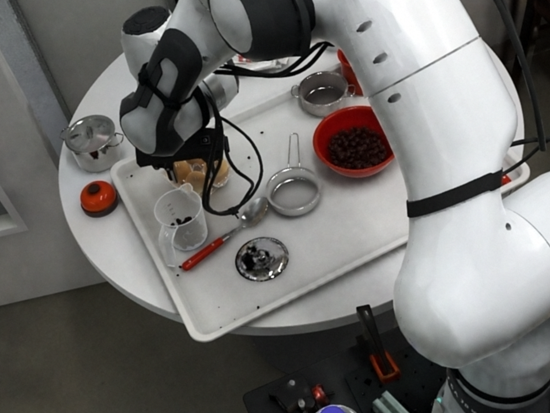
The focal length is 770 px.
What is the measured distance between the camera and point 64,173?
1.530 metres

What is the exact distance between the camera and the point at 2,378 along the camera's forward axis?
2.103 m

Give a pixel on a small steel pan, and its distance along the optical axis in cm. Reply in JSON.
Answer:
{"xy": [298, 196], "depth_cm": 139.7}

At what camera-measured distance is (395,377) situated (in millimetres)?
1030

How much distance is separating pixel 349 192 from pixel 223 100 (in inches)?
15.24

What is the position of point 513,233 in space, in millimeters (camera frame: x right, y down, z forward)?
(198, 22, 635)

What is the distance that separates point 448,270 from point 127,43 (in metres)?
0.639

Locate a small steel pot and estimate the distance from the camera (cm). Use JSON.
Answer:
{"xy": [326, 100], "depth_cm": 154.1}

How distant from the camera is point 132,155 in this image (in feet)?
4.873

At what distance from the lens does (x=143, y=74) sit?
949 millimetres

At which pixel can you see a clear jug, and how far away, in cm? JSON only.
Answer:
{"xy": [174, 201], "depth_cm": 135.6}

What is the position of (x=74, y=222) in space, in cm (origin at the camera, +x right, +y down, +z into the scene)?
(-37.4, 2.9, 144.7)

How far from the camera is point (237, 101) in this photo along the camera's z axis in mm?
1587

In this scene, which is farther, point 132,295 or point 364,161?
point 364,161

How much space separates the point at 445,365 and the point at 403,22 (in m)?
0.288

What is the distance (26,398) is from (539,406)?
1589 mm

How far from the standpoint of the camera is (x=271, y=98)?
153.5 centimetres

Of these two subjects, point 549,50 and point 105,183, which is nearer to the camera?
point 105,183

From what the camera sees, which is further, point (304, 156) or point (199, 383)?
point (199, 383)

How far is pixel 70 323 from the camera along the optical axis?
7.162ft
